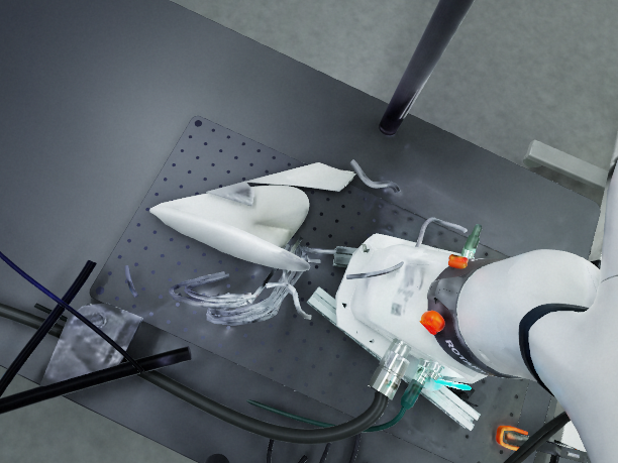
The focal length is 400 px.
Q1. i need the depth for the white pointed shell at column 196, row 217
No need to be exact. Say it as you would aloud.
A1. forty-nine centimetres

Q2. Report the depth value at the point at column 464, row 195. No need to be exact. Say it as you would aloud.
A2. sixty-four centimetres

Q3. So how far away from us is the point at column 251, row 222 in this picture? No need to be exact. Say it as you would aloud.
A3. fifty-eight centimetres

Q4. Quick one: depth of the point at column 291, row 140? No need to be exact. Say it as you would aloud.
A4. sixty-four centimetres

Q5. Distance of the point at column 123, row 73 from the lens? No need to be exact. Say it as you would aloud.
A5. sixty-four centimetres

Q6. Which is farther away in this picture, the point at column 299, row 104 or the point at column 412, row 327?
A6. the point at column 299, row 104

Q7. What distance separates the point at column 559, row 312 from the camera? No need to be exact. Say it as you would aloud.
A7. twenty-seven centimetres

